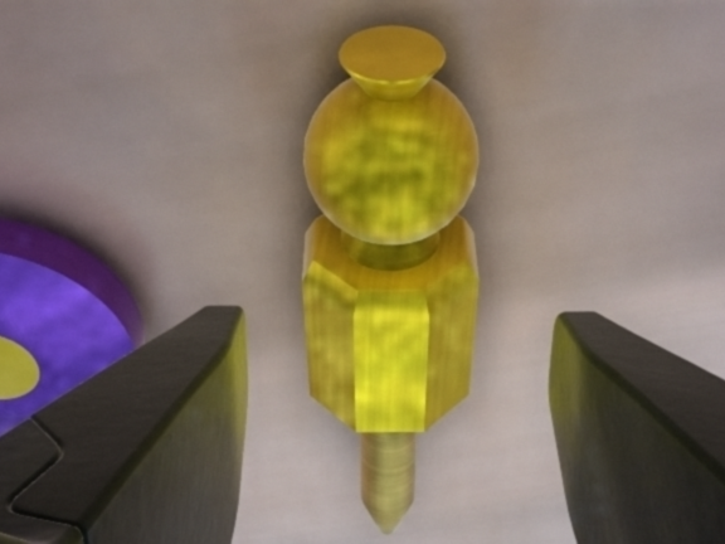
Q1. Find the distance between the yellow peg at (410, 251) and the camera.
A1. Roughly 0.119 m

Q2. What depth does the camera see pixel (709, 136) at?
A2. Roughly 0.126 m

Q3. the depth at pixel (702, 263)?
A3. Roughly 0.140 m

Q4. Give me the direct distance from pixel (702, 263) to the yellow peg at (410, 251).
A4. Roughly 0.045 m

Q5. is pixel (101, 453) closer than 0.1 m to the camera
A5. Yes

